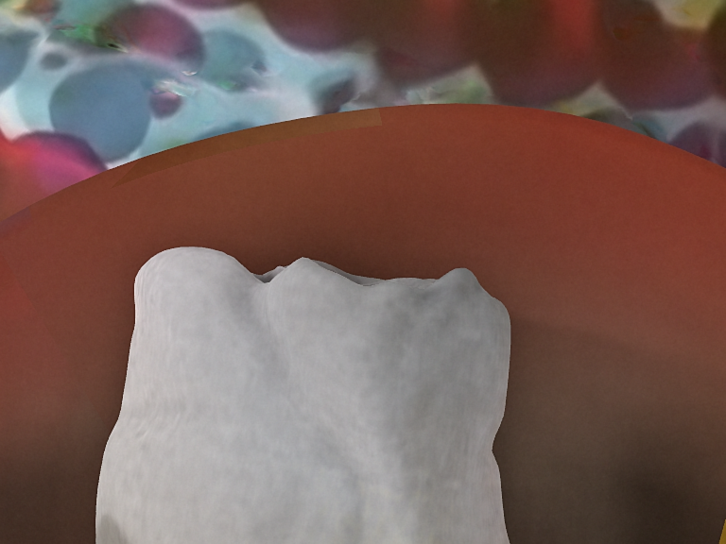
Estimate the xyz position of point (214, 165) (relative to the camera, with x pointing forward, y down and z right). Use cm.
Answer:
(14.8, -2.1, -2.9)

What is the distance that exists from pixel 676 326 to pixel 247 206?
0.09 meters

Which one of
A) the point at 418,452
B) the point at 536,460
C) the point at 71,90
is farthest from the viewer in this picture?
the point at 71,90

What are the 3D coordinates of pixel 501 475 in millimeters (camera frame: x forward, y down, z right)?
(136, 37, 25)

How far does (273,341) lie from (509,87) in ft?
0.41

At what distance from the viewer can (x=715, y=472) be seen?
0.14m

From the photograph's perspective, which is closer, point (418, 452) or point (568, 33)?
point (418, 452)

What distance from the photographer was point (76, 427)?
13.5 centimetres

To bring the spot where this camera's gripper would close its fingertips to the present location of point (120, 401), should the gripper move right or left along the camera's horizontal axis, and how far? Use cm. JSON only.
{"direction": "left", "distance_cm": 4.2}

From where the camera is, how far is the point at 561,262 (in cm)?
14.7

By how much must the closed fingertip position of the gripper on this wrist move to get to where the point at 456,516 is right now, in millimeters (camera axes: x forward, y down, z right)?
(-3, -3, 13)

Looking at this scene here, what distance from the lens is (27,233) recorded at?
0.14 meters

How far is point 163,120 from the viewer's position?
0.18 m

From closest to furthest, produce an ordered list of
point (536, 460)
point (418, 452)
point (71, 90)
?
point (418, 452) < point (536, 460) < point (71, 90)

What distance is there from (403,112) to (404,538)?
94 mm

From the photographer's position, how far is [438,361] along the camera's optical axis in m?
0.09

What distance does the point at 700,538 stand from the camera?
0.444 feet

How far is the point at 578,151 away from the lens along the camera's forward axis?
153mm

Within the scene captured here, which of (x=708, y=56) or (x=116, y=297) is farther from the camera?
(x=708, y=56)

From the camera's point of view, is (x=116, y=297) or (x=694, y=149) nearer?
(x=116, y=297)

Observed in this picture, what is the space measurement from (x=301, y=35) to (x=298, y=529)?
14.5 centimetres

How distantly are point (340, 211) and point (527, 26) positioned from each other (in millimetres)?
89

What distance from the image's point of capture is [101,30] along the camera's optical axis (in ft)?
0.65

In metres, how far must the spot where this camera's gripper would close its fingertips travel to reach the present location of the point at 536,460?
0.06

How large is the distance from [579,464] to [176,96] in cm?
12.5

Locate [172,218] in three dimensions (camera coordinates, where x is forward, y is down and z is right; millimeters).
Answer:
(145, -10, -37)
